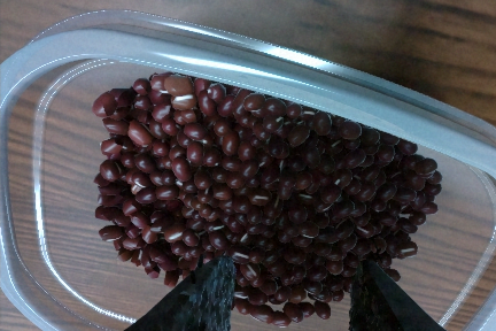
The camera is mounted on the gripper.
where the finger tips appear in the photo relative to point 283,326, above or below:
Above
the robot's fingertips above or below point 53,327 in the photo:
Above
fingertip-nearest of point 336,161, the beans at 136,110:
Point 336,161
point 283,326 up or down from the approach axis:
Down
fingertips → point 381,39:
10.4 cm
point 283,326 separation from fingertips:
5.6 cm
